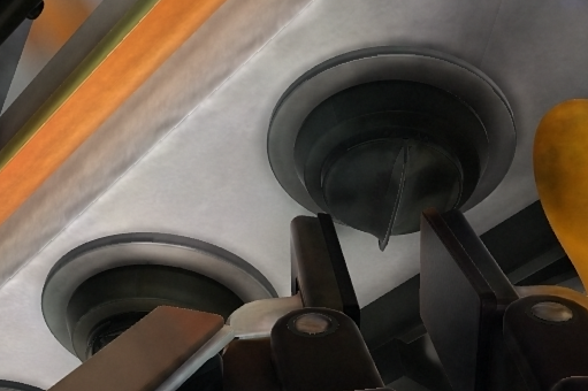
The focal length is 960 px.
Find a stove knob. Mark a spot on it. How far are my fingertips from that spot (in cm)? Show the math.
Where the fingertips would meet: pixel (374, 256), depth ≈ 17.3 cm
Stove knob: pixel (421, 130), depth ≈ 17.9 cm
Ahead = object depth - fingertip depth = 17.9 - 17.3 = 0.6 cm
Right of the fingertips ≈ 1.0 cm
Down from the fingertips ≈ -2.3 cm
Straight-line distance = √(ahead² + right² + down²) = √(0.6² + 1.0² + (-2.3)²) = 2.6 cm
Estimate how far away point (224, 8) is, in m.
0.191
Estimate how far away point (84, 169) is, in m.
0.220
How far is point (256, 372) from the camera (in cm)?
12.7
